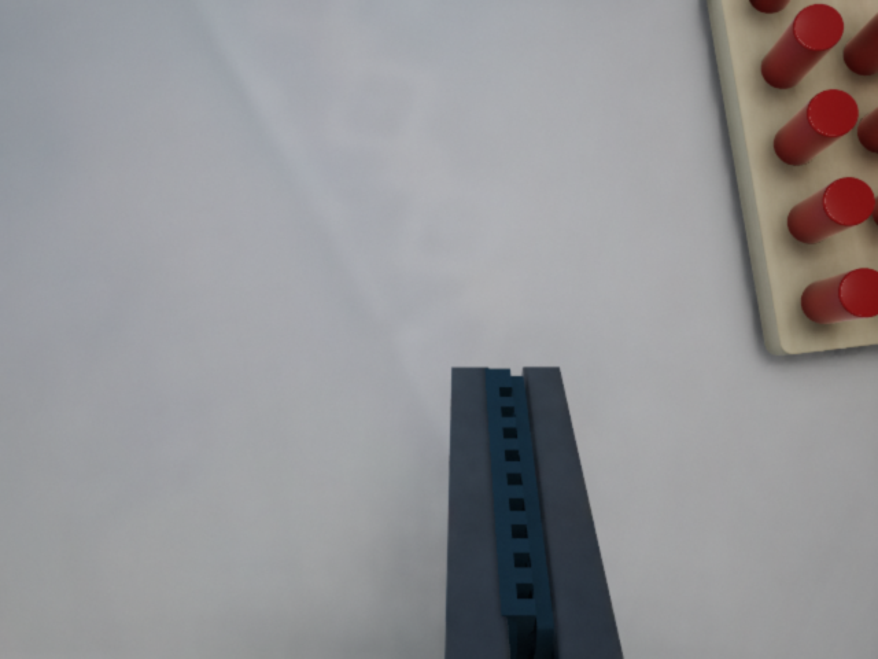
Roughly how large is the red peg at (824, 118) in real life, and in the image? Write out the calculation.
Physical size ≈ 3.0 cm
Opposite edges: (776, 155), (853, 97)
Size in the image = √((853 - 776)² + (155 - 97)²) = 96 px
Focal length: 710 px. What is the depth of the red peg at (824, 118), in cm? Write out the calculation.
Distance = focal length · physical size / size in the image = 710 · 3.0 / 96 = 22.2 cm
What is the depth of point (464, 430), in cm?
10.3
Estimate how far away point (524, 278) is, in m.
0.26
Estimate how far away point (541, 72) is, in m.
0.26
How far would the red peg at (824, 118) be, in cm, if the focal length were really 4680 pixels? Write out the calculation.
Distance = focal length · physical size / size in the image = 4680 · 3.0 / 96 = 146.2 cm
